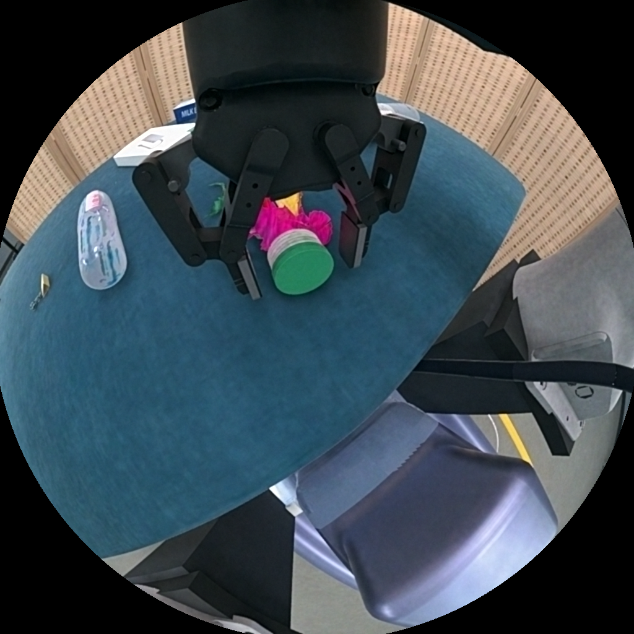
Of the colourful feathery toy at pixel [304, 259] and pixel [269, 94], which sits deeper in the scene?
the colourful feathery toy at pixel [304, 259]

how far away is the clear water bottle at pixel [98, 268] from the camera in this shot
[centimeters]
12.6 centimetres

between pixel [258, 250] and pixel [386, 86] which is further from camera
pixel [386, 86]

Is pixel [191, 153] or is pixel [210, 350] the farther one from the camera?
pixel [210, 350]

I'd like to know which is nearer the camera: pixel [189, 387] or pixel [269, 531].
pixel [189, 387]

